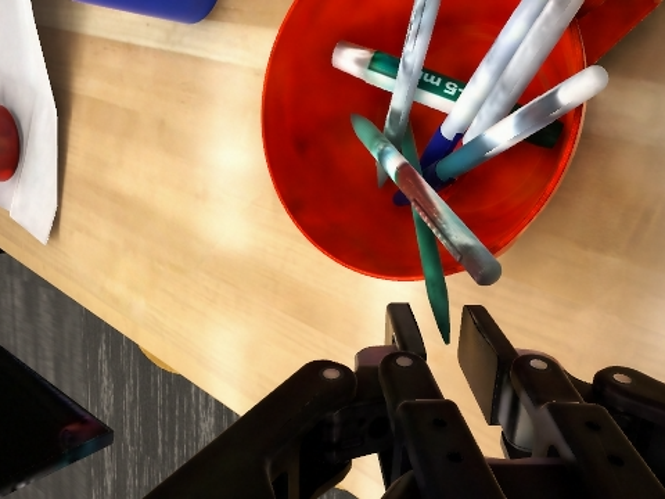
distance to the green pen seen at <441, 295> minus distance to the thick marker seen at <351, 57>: -6.1 cm
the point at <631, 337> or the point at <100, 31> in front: the point at <631, 337>
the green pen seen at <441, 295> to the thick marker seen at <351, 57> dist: 12.7 cm
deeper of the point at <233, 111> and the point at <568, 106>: the point at <233, 111>
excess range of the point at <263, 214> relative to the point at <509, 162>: 10.2 cm
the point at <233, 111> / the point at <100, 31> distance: 17.7 cm
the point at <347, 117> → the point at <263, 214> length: 10.7 cm
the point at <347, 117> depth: 27.0 cm
